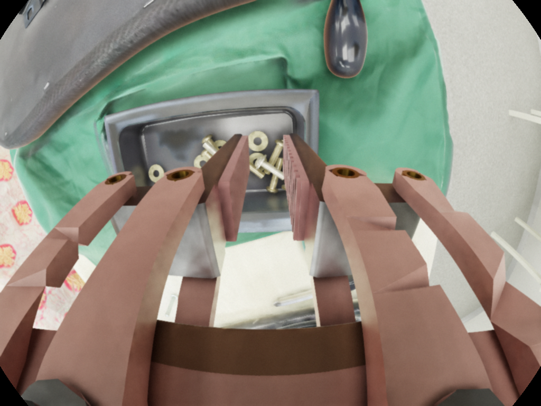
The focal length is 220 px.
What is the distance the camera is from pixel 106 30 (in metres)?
0.087

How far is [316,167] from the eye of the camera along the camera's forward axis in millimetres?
60

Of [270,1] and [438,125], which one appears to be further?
[438,125]

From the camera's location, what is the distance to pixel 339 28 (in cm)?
11.3

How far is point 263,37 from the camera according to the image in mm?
142

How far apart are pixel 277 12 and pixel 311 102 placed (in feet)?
0.304

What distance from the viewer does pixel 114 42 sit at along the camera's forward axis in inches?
3.66

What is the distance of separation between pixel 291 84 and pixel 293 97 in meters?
0.040

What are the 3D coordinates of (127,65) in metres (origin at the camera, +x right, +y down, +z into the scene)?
(-0.133, -0.128, 0.143)

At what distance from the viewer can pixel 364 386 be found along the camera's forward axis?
0.044ft

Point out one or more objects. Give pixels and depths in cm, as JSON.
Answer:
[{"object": "black screwdriver", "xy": [339, 34], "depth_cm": 11.5}, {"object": "silver bolt", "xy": [269, 168], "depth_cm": 17.6}, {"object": "black-handled screwdriver", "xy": [308, 294], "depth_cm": 25.3}, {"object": "gold washer", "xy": [259, 148], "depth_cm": 17.8}]

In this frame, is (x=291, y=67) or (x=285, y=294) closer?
(x=291, y=67)

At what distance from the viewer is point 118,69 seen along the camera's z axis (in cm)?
14.3

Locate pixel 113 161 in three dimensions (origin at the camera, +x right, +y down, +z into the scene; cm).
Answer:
(-13.1, -3.5, 14.7)

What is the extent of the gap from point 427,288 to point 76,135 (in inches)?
10.84

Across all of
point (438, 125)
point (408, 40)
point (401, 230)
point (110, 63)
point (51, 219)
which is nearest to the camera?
point (401, 230)

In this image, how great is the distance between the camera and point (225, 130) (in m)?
0.173
